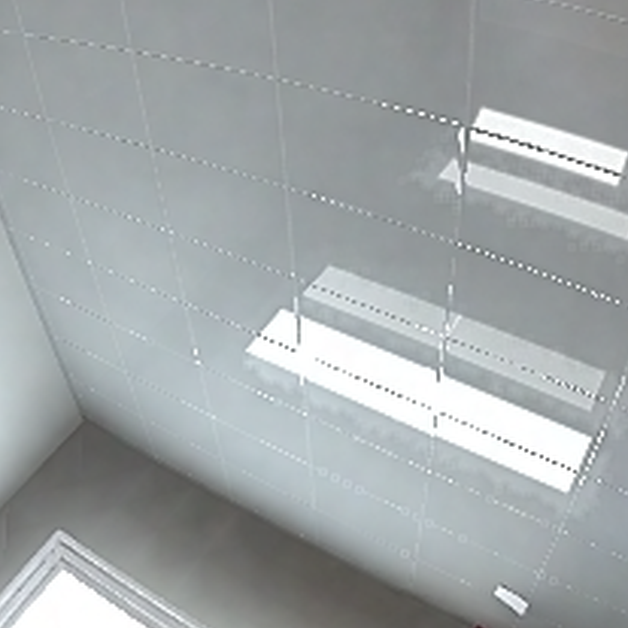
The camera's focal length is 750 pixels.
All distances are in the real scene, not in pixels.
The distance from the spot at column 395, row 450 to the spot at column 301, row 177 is 0.65 metres.
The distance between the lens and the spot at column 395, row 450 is 1.56 metres.
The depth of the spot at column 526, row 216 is 1.01 metres.
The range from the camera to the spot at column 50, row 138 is 1.52 metres.
